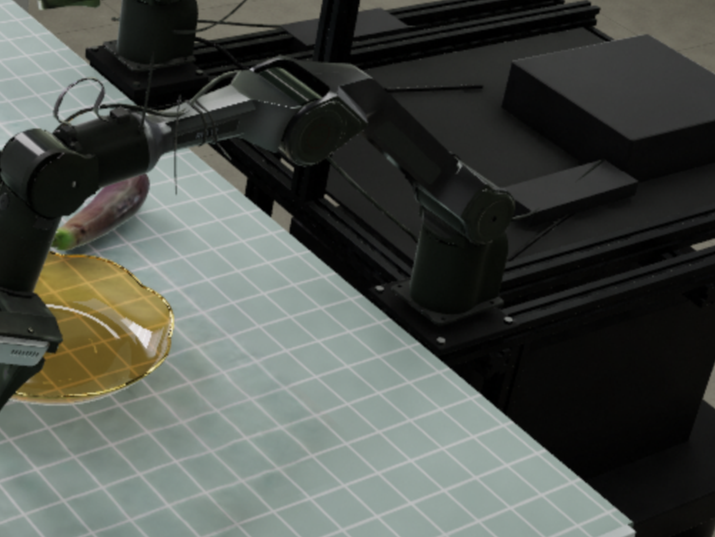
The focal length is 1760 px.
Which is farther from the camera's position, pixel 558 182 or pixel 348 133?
pixel 558 182

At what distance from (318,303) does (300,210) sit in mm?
308

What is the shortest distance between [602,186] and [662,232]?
11.0cm

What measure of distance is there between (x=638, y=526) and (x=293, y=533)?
1.018 m

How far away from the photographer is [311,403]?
5.541 ft

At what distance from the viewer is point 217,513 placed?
1.530 m

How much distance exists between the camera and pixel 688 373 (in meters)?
2.506

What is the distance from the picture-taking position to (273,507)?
1.549 metres

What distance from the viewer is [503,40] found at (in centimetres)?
258.1

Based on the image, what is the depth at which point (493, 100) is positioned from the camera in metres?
2.407

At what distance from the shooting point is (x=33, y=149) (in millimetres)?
1432

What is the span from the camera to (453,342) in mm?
1836

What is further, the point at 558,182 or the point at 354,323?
the point at 558,182

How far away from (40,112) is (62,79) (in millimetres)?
94

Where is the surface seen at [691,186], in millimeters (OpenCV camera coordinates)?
(426, -105, 2290)

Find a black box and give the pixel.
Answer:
(640, 100)

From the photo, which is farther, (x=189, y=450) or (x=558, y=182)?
(x=558, y=182)

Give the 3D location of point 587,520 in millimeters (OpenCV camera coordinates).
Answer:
(208, 228, 1610)
